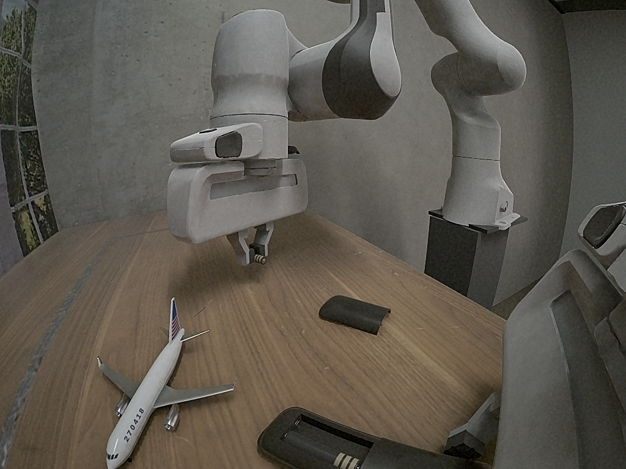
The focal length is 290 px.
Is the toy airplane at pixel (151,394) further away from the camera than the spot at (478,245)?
No.
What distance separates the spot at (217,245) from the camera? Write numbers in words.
Four hundred eighty-eight millimetres.
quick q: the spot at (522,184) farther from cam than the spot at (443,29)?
Yes.
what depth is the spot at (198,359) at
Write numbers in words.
Two hundred eighteen millimetres.
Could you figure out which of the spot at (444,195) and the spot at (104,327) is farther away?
The spot at (444,195).
